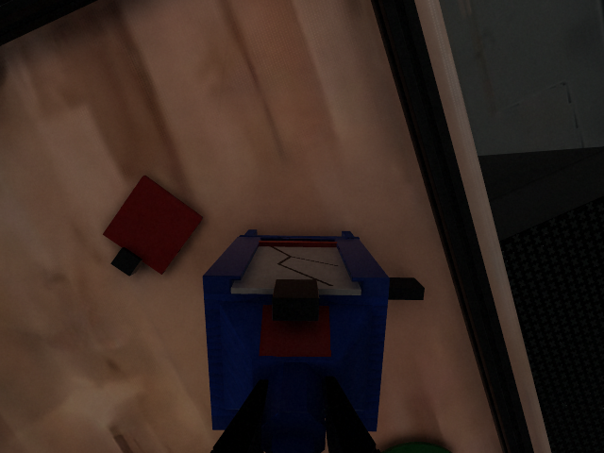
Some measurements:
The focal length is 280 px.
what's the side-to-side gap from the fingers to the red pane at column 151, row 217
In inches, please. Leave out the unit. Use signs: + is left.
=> 4.7
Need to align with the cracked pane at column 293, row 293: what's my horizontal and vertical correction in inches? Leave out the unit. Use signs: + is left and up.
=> 0.0, 1.6
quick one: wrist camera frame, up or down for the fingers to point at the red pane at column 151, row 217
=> up
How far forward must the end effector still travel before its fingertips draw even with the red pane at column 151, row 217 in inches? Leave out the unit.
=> 5.0
